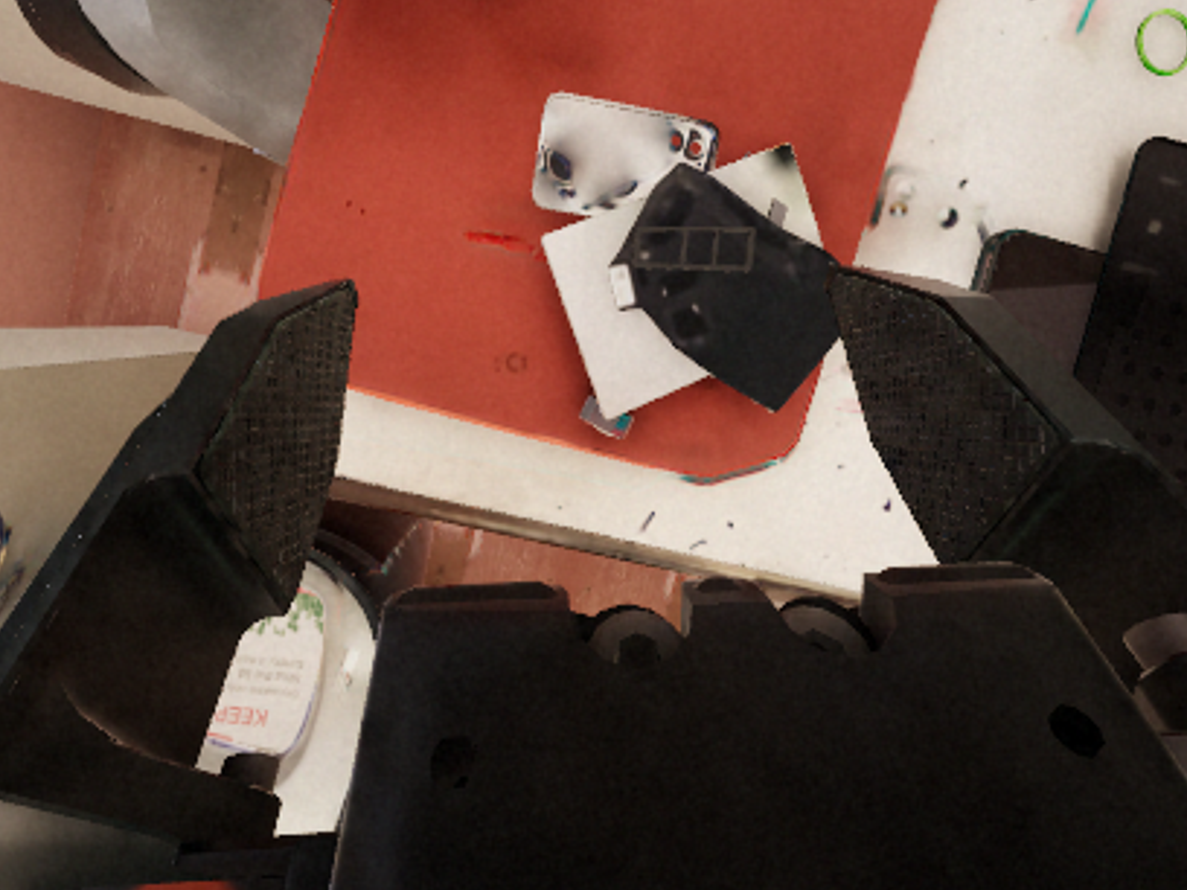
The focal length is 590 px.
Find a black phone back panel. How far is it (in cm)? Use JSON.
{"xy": [1179, 228], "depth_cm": 22.2}
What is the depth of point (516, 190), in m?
0.209
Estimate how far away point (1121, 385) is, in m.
0.225
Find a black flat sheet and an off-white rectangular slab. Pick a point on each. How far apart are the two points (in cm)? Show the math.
Black flat sheet: at (728, 330), depth ≈ 19.3 cm
Off-white rectangular slab: at (621, 353), depth ≈ 19.5 cm
Difference across the image ≈ 3.6 cm
Depth difference = 19.5 − 19.3 = 0.2 cm
Distance = √(difference across the image² + depth difference²) = √(3.6² + 0.2²) = 3.6 cm
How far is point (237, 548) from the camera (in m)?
0.065
